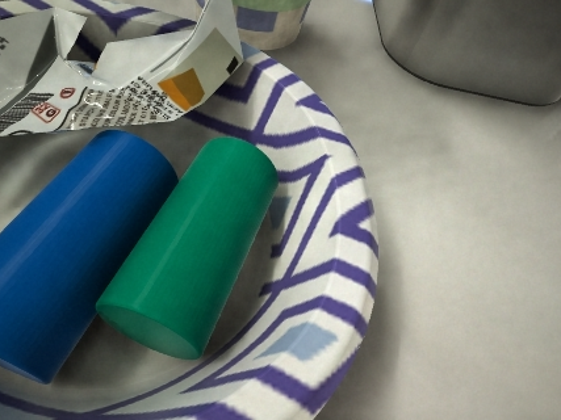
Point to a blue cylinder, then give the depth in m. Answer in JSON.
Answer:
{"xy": [40, 323], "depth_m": 0.075}

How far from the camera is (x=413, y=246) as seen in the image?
0.145m

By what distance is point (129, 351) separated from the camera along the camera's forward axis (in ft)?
0.328

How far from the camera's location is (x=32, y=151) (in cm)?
13.0

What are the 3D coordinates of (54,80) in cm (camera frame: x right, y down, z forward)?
(-7.0, -4.0, 11.2)

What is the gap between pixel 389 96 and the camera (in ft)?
0.655

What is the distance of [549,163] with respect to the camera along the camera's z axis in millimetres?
195

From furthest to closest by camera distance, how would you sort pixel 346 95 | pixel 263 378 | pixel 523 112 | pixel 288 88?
1. pixel 523 112
2. pixel 346 95
3. pixel 288 88
4. pixel 263 378

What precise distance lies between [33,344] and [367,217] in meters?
0.081

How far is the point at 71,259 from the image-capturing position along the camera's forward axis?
82 millimetres

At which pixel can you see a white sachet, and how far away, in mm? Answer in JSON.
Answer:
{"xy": [167, 83], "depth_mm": 114}

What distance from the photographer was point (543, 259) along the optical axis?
0.155 m

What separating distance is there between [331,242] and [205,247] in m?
0.032

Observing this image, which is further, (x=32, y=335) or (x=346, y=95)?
(x=346, y=95)

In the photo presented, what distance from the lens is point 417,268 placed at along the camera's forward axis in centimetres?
13.9

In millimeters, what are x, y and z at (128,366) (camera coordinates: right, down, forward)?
(-41, 42, 98)

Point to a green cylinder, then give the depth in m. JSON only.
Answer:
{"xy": [217, 221], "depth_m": 0.096}

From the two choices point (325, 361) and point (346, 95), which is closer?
point (325, 361)

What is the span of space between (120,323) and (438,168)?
0.147m

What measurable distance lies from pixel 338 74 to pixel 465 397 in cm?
15.8
